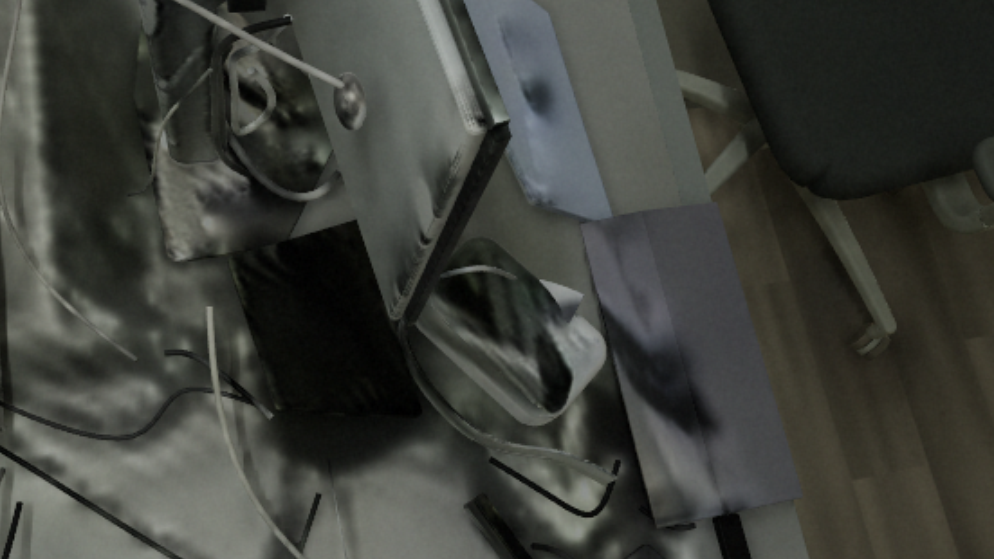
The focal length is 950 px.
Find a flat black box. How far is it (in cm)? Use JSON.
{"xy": [361, 370], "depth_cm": 89.3}
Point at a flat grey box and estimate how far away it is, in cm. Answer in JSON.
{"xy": [666, 386], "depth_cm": 91.0}
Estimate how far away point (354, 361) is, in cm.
89.4
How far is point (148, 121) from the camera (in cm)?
93.7
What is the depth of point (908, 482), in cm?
177.0
